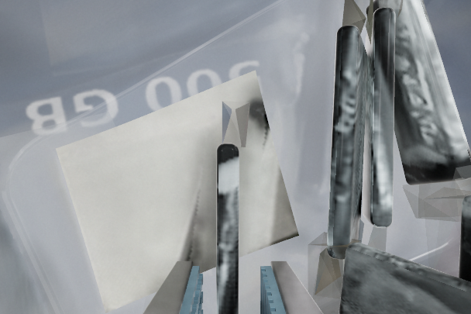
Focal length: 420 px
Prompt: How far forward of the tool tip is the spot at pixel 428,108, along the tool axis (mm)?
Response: 20

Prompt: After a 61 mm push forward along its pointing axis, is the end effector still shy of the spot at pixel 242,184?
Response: nope

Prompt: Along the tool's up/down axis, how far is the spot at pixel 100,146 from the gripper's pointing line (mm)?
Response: up: 44

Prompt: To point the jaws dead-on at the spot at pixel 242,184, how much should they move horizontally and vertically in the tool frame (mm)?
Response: right: 4; up: 30

